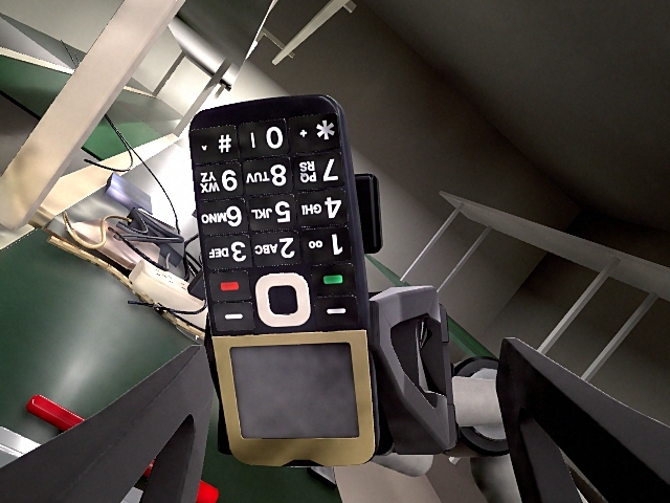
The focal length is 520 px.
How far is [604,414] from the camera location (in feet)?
0.24

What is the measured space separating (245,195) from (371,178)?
0.13 m

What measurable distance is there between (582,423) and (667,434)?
1.1 cm

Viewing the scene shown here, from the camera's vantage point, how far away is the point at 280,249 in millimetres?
149

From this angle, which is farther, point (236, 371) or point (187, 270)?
point (187, 270)

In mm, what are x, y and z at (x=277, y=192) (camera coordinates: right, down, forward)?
(-16, -17, 146)

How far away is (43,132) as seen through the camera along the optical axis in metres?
0.53

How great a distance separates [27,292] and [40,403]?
16.4 cm

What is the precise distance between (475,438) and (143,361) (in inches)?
12.45

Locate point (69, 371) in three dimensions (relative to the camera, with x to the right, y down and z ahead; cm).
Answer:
(-20.6, 9.3, 40.3)

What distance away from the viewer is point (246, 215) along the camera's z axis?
0.488 feet

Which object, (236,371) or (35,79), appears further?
(35,79)

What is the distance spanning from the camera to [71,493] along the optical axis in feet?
0.20

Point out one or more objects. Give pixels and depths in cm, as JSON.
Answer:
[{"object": "red marker pen", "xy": [59, 418], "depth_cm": 33.7}, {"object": "blue-purple block", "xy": [131, 196], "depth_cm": 92.9}]

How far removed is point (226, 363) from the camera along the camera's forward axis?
15.7cm

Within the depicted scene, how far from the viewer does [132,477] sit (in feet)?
0.25

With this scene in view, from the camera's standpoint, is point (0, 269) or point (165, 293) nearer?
point (0, 269)

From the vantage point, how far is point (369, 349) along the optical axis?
0.15 meters
